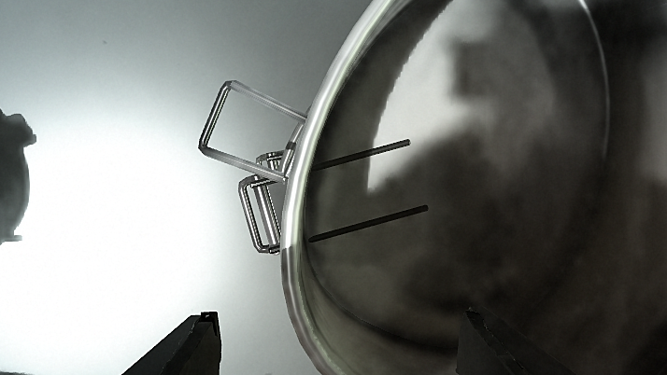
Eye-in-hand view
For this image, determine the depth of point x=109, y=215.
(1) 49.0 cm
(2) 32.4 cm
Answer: (2)
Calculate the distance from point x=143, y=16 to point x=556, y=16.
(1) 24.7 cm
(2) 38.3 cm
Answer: (1)
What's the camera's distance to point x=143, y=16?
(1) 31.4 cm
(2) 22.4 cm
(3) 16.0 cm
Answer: (1)
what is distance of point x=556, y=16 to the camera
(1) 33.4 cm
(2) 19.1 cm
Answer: (2)
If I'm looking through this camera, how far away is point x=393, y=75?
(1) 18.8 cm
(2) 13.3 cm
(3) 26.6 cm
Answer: (1)
